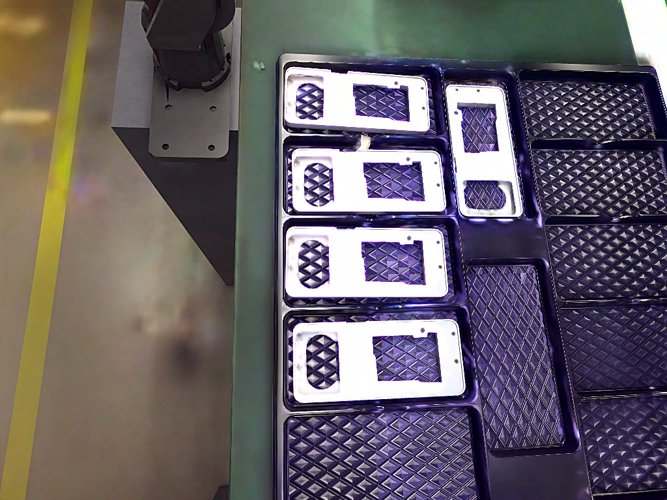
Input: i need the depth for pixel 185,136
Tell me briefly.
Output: Pixel 185,136 sits 38.2 centimetres from the camera.
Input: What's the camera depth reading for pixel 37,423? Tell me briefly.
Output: In camera coordinates, pixel 37,423 has a depth of 99.4 centimetres.
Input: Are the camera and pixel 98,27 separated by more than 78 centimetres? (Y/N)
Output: Y
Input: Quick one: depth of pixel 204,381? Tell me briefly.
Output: The depth at pixel 204,381 is 105.8 centimetres.
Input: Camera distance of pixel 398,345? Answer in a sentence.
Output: From the viewpoint of this photo, pixel 398,345 is 35.2 centimetres away.
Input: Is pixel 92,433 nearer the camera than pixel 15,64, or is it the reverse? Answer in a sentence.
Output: In the comparison between pixel 92,433 and pixel 15,64, the closer to the camera is pixel 92,433.
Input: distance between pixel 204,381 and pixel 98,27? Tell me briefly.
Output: From pixel 204,381 to pixel 98,27 it is 111.0 centimetres.
